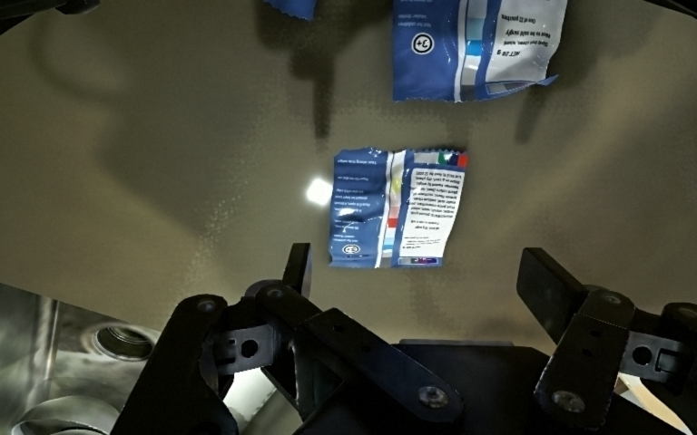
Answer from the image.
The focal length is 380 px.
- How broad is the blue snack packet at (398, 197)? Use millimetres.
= 65
